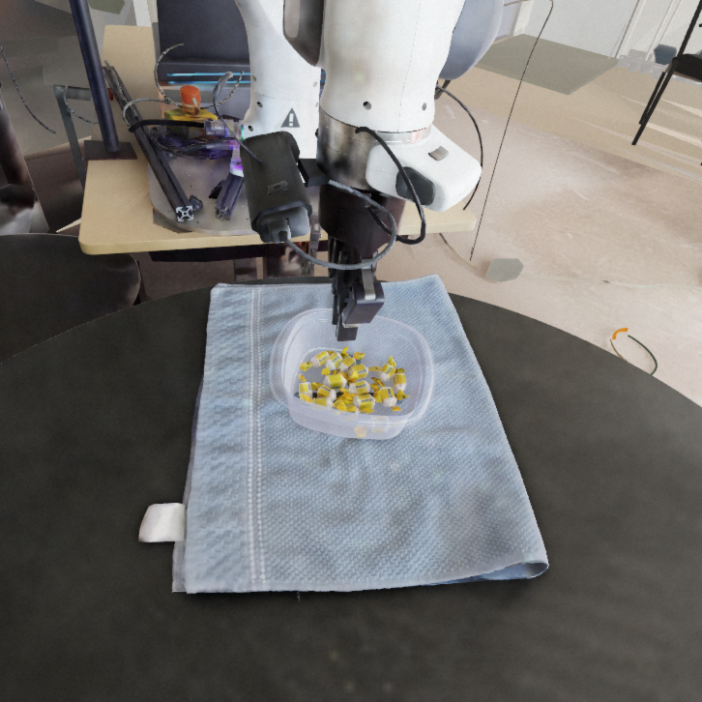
So how far away from us is the spot at pixel 456,410 in this picture?
23.7 inches.
Is the spot at pixel 158,528 nearer the camera than the spot at pixel 190,112, or is it the reverse?
The spot at pixel 158,528.
The spot at pixel 507,410: less than 10 inches from camera? Return a boolean.
False
Range to the spot at pixel 374,561?
18.3 inches.
